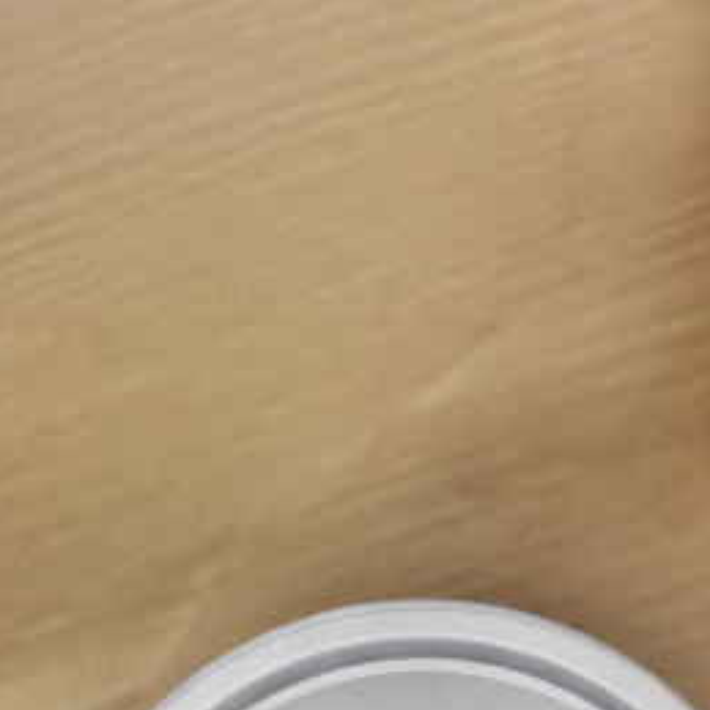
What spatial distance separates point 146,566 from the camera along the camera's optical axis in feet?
0.820

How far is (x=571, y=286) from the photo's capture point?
0.255 m

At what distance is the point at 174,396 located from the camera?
25.4 cm

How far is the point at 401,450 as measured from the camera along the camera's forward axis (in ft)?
0.825

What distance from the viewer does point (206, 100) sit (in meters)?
0.262

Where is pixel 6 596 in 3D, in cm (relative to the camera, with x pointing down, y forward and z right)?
(3.6, 25.0, -5.2)

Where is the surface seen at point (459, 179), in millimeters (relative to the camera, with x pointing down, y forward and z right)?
(-26, 258, 16)

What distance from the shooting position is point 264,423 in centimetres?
25.3

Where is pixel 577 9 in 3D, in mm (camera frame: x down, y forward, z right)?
(-52, 262, 34)

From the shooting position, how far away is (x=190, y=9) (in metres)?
0.265

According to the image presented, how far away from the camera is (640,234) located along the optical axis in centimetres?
25.6

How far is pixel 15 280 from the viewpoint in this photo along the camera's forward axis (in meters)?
0.258
